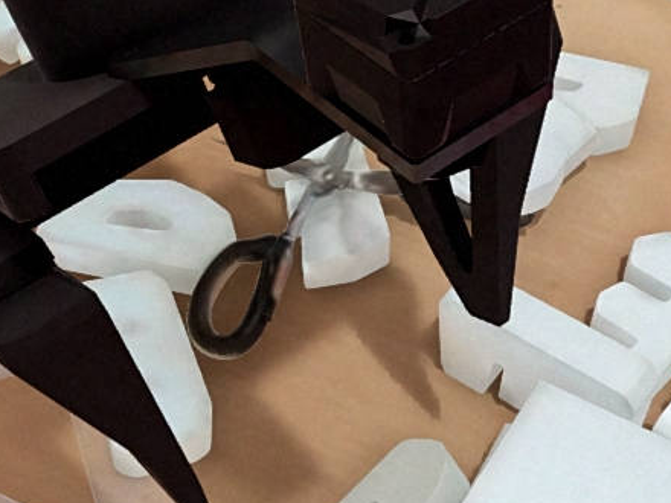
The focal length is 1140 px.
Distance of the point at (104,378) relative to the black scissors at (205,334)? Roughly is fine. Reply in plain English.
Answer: Straight-line distance, the black scissors at (205,334) to the point at (104,378): 6 in.
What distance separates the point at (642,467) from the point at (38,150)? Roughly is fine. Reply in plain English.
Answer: The distance of the point at (642,467) from the point at (38,150) is about 7 in.
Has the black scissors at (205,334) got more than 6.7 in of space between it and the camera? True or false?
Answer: True.
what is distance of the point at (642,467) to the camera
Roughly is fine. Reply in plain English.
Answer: The estimated depth of the point at (642,467) from the camera is 12 in.
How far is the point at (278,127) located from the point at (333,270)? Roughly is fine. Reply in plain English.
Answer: Between the point at (278,127) and the point at (333,270), the distance is 7 in.
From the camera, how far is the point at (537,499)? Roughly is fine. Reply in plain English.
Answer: The scene depth at the point at (537,499) is 12 in.
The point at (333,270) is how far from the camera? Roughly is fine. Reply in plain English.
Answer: In this image, the depth of the point at (333,270) is roughly 15 in.
